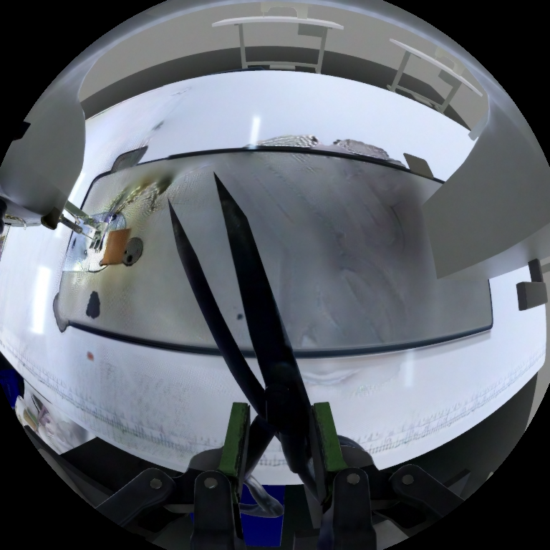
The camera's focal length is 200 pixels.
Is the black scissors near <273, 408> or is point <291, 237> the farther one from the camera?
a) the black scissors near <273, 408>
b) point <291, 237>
b
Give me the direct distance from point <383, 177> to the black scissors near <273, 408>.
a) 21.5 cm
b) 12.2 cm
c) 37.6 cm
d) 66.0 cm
a
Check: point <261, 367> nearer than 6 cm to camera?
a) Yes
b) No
b
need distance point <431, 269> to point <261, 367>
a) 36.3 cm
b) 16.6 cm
b
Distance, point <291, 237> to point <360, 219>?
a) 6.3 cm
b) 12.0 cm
a
